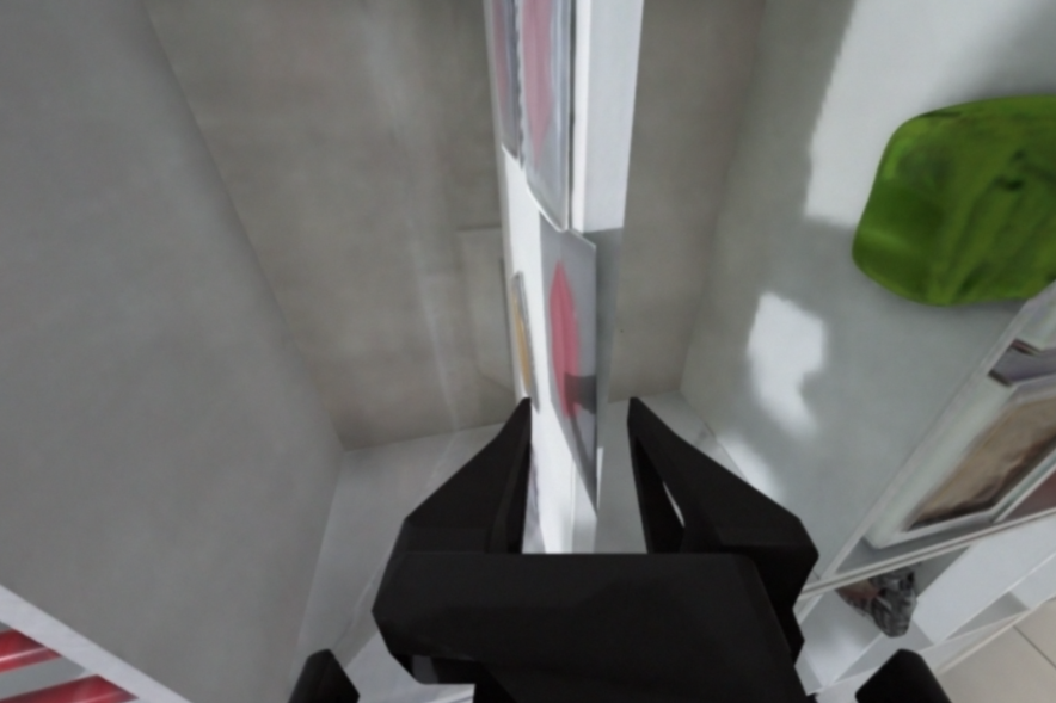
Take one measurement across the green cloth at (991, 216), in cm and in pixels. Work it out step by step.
True size ≈ 10.3 cm
Edges: (991, 99), (991, 300)
Size in pixels = 300 - 99 = 201 px
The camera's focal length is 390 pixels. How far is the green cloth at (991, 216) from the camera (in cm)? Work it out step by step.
Distance = focal length * true size / size in pixels = 390 * 10.3 / 201 = 20.0 cm
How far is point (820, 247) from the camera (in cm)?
33.6
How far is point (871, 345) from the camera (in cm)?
30.3
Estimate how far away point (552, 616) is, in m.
0.068
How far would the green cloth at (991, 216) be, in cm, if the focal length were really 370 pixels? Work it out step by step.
Distance = focal length * true size / size in pixels = 370 * 10.3 / 201 = 19.0 cm
